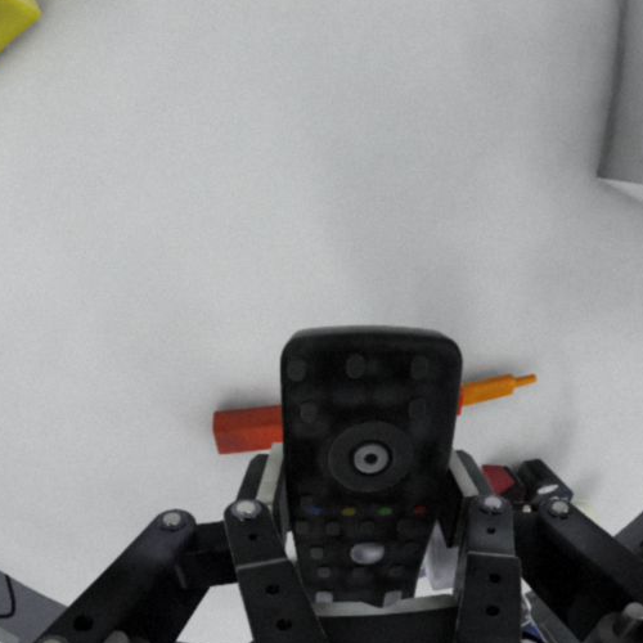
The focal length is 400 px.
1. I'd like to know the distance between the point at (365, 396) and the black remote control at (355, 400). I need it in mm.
3 mm
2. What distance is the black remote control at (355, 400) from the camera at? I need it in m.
0.108 m
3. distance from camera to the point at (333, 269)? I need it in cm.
18.6 cm
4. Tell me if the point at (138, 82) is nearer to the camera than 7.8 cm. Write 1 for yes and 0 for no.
0
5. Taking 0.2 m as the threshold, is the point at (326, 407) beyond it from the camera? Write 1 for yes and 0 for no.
0
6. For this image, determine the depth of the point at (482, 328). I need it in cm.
21.5 cm
